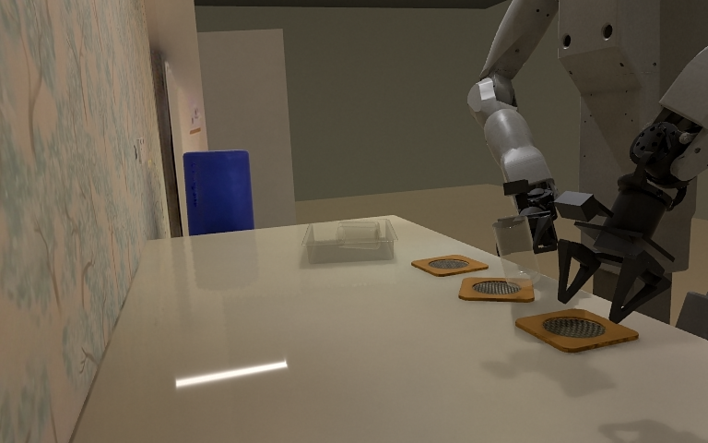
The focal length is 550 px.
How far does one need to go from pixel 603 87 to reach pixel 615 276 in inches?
16.15

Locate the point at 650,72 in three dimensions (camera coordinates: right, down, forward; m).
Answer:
(0.576, -0.289, 1.076)

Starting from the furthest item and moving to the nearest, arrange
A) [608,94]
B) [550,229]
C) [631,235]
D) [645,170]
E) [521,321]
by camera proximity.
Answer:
1. [608,94]
2. [550,229]
3. [521,321]
4. [645,170]
5. [631,235]

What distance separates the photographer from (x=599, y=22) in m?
1.086

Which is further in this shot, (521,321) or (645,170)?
(521,321)

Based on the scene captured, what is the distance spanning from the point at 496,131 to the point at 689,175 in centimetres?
69.1

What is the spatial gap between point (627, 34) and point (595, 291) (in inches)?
22.44

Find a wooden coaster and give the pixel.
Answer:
[567, 331]

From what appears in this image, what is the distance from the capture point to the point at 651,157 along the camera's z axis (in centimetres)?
66.3

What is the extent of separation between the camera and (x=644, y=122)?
109.0 cm

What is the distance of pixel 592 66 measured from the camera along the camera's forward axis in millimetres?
1146

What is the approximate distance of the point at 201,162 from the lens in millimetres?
2119

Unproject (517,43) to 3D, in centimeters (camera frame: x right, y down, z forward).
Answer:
(41.8, -45.3, 141.5)

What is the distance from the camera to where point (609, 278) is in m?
1.238

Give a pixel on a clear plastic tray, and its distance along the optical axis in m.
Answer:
[317,253], 1.429 m

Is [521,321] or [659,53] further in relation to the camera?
[659,53]

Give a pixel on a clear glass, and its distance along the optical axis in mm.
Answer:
[512,245], 970 mm

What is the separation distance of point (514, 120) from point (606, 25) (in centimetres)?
30.6

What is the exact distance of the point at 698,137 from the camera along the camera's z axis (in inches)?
25.22

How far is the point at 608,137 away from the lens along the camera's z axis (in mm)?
1175
